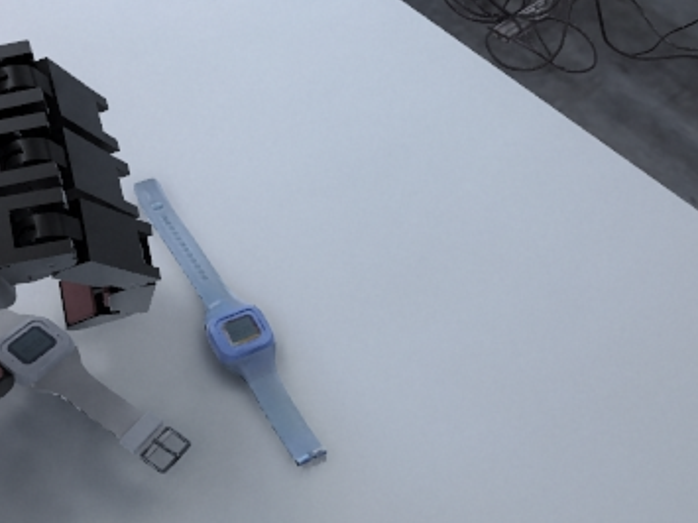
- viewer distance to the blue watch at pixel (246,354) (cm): 54.3
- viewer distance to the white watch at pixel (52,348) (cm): 50.6
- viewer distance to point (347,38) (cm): 75.4
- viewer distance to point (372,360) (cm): 56.2
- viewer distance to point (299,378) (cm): 54.9
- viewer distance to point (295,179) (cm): 64.9
